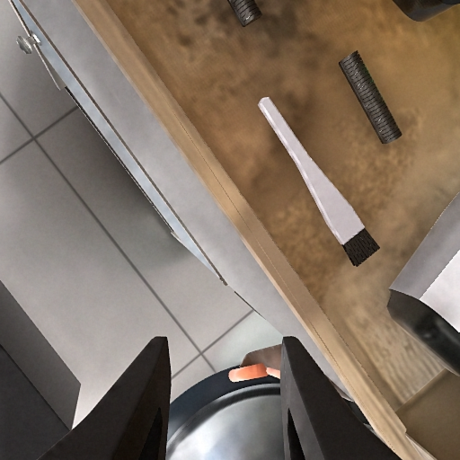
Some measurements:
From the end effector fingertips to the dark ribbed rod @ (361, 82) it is 119 millimetres.
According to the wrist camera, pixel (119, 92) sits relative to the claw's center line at 18 millimetres up.
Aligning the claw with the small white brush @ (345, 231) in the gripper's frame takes 45 millimetres to the right and 14 millimetres down.
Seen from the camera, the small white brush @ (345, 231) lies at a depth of 181 millimetres.
